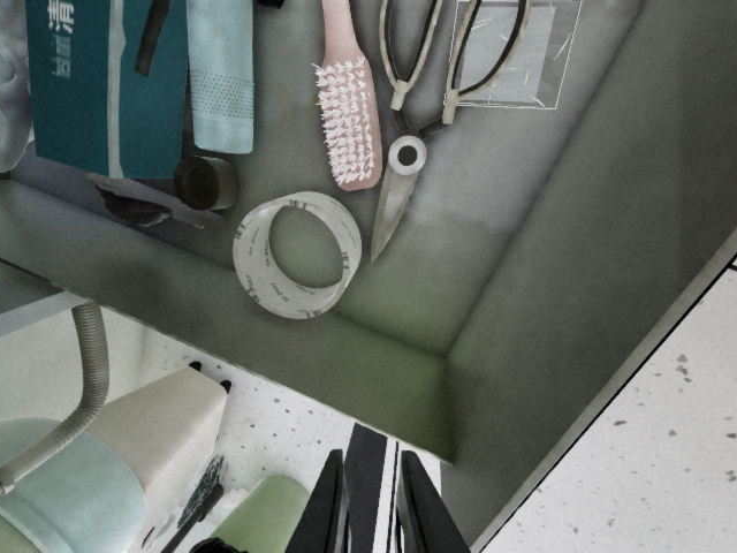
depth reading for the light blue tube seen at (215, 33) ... 171mm
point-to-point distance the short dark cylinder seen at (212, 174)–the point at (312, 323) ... 124mm
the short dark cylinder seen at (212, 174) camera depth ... 209mm
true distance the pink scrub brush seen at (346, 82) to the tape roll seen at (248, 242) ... 119mm
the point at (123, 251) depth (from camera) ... 228mm
